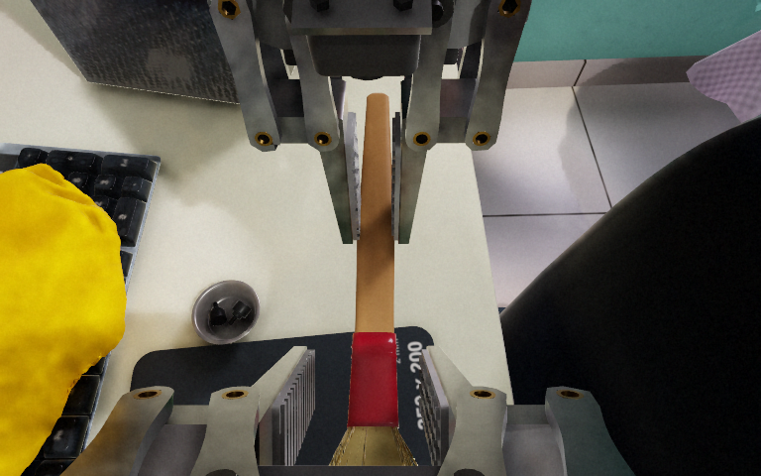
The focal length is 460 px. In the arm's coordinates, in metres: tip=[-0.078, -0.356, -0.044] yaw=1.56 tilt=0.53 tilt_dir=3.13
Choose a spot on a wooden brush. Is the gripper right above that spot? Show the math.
Wooden brush: at (374, 299)
Going straight down, the gripper lands at: (367, 383)
Offset right in the image ≈ 0.002 m
Offset up in the image ≈ 0.034 m
Image right, in the arm's axes = (cos(yaw), sin(yaw)) = (cos(1.56), sin(1.56)) = (0.011, 1.000)
Image up, in the arm's axes = (-sin(yaw), cos(yaw)) = (-1.000, 0.011)
Move = offset right × image right + offset up × image up = 0.002 × (0.011, 1.000) + 0.034 × (-1.000, 0.011) = (-0.034, 0.002) m
Goal = tip + move = (-0.078, -0.356) + (-0.034, 0.002) = (-0.112, -0.354) m
Length of the move = √((-0.034)² + 0.002²) = 0.034 m
Lined up (within 0.02 m)? 0.034 ≥ 0.02, so no
